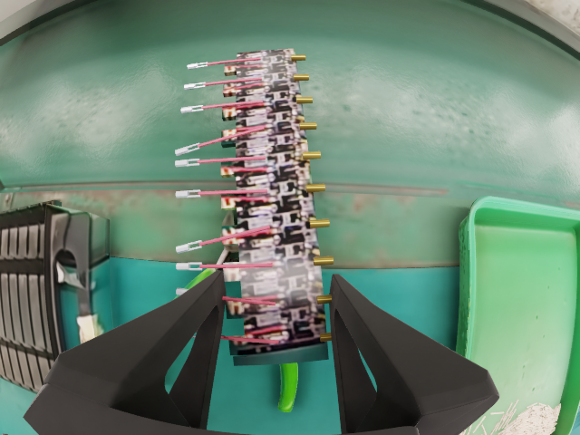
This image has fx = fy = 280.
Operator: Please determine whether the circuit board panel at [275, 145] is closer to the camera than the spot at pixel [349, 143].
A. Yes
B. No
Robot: A. Yes
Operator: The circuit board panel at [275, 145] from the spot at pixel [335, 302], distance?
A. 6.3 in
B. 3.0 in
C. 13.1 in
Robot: B. 3.0 in
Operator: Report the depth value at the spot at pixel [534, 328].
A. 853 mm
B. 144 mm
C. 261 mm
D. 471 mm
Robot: B. 144 mm
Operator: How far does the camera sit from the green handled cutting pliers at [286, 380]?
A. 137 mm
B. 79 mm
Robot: A. 137 mm
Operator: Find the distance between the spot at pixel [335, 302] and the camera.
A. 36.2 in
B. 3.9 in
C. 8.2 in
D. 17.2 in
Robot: B. 3.9 in
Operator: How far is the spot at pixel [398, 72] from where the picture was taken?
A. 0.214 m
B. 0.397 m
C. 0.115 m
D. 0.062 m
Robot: A. 0.214 m
